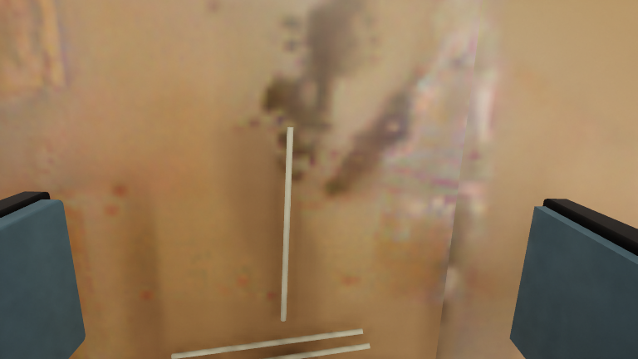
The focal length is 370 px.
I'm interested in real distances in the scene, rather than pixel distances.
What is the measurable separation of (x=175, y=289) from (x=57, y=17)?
8.4 centimetres

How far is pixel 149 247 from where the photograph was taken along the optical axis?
0.113m

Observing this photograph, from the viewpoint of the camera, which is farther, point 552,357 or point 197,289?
point 197,289

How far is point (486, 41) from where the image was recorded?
0.101 m

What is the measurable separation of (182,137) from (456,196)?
83 mm

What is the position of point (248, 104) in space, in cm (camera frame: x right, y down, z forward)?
(-2.0, -2.1, 10.3)

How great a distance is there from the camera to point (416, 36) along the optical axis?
99 millimetres

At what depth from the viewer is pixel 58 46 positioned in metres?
0.098

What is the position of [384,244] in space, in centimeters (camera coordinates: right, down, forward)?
(2.0, 2.0, 11.4)

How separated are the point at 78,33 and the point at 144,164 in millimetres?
38

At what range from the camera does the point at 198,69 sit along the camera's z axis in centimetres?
10.0

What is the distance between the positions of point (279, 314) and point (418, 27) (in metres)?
0.096

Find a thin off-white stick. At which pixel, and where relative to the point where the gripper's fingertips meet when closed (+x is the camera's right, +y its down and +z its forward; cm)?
(289, 184), offset (-0.5, -1.6, 3.7)

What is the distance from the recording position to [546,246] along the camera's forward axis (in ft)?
0.206

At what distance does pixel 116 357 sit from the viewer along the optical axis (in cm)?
12.3

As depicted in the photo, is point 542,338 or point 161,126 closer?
point 542,338

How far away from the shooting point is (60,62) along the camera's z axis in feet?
0.326
